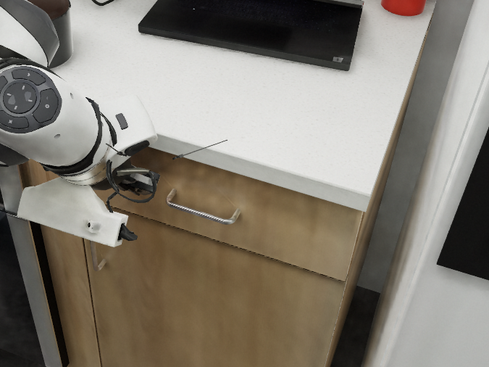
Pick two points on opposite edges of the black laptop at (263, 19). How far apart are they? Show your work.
Actual size: about 35.6 cm
Edge pixels: (156, 1), (357, 36)
Size in pixels = sqrt((357 - 156)^2 + (36 - 1)^2) = 204 px
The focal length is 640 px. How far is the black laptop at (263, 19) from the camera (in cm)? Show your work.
Distance from the camera = focal length * actual size / size in pixels = 640 * 35.6 / 204 = 111.7 cm
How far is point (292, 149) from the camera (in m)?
0.860
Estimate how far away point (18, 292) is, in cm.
123.4
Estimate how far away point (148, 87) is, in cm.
94.5
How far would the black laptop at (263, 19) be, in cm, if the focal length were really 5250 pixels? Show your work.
Distance from the camera = focal length * actual size / size in pixels = 5250 * 35.6 / 204 = 916.2 cm
